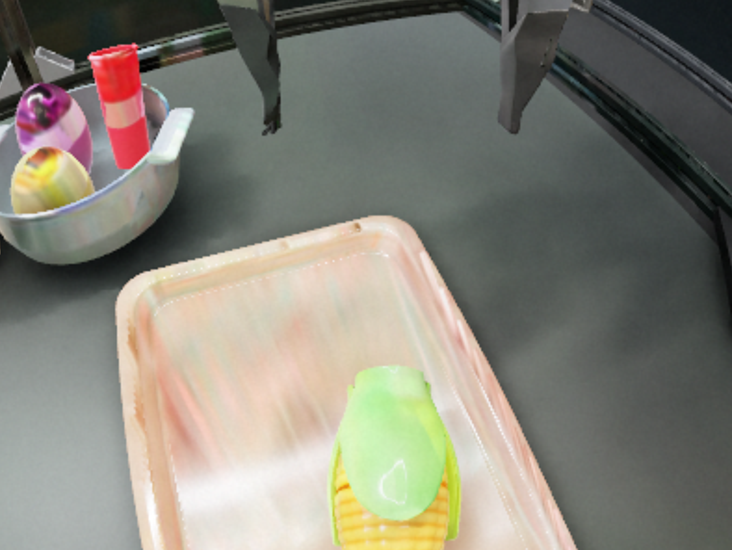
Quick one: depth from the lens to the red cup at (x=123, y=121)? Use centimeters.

24.2 centimeters

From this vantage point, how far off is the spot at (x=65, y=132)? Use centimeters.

22.8 centimeters

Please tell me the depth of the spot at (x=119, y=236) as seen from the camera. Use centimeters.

22.2 centimeters

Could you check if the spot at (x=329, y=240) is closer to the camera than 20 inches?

yep

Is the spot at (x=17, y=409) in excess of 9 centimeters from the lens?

yep

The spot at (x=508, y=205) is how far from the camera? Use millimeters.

273 millimeters

